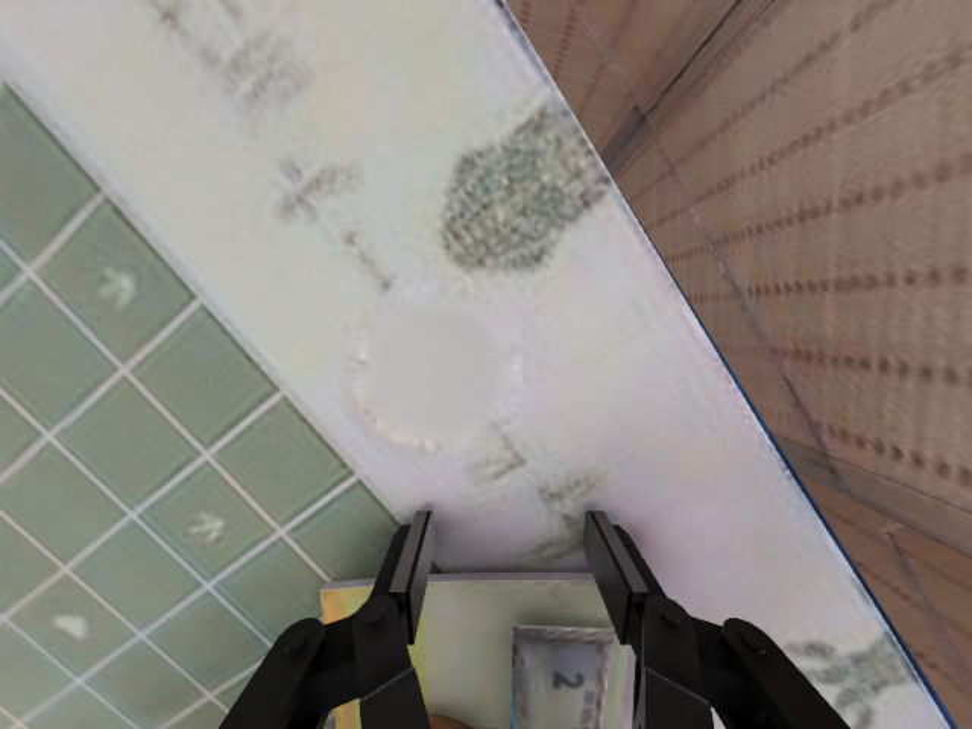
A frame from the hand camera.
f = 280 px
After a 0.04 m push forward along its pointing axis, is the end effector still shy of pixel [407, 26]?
No

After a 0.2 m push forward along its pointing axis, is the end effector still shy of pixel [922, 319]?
No

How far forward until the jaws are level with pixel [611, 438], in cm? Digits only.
0.7

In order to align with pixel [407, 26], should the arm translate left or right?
left

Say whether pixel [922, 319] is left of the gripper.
No

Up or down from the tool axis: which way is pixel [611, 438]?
up

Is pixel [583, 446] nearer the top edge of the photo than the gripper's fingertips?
Yes

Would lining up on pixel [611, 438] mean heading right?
Yes

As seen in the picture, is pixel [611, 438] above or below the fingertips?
Above

